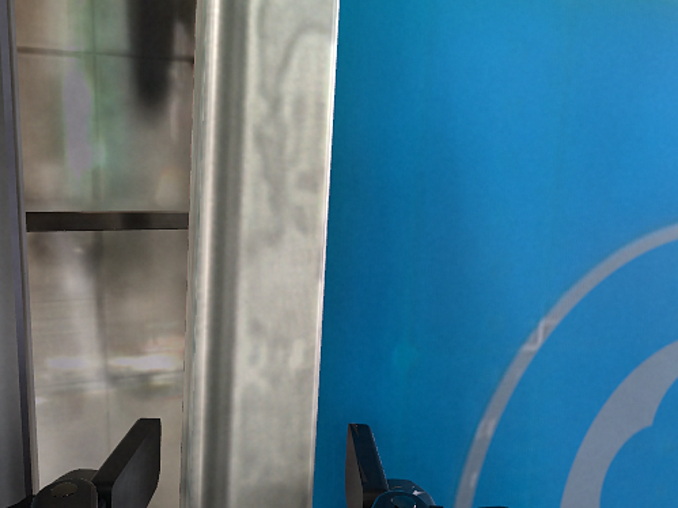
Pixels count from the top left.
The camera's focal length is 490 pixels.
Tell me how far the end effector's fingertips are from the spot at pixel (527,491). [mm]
Approximately 117 millimeters
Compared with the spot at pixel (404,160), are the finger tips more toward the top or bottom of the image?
Bottom
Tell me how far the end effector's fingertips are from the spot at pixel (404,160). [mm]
Approximately 104 millimeters
